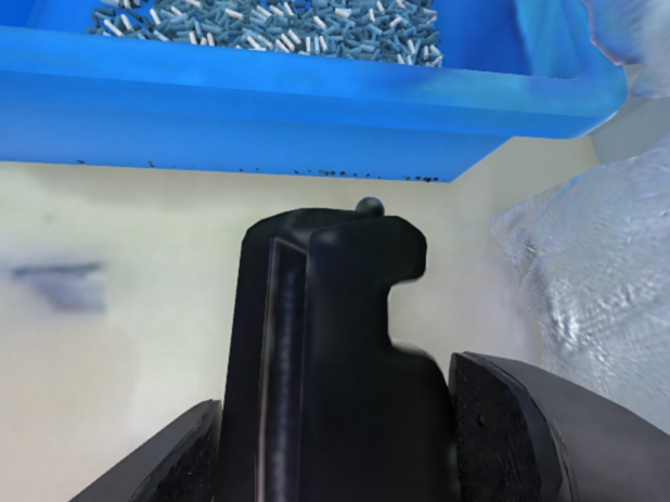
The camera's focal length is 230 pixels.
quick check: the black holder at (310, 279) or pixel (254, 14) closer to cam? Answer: The black holder at (310, 279)
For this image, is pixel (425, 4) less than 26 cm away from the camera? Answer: Yep
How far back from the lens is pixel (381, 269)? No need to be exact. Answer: About 6 cm
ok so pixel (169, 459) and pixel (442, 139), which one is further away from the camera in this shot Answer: Pixel (442, 139)
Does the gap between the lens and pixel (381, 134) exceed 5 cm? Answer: Yep
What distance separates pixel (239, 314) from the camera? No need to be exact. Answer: About 7 cm
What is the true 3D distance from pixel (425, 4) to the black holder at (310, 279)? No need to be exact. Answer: About 19 cm
